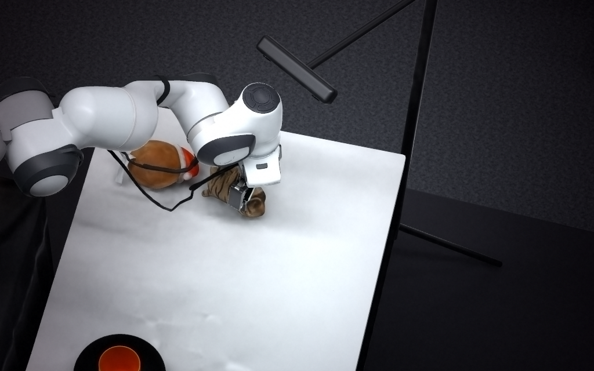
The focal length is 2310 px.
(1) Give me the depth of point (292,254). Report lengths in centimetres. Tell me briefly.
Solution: 449 cm from the camera.
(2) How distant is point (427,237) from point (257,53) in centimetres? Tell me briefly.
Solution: Roughly 77 cm.
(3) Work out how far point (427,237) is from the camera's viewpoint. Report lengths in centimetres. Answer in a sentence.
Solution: It's about 513 cm away.
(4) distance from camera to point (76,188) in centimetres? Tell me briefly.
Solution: About 541 cm from the camera.
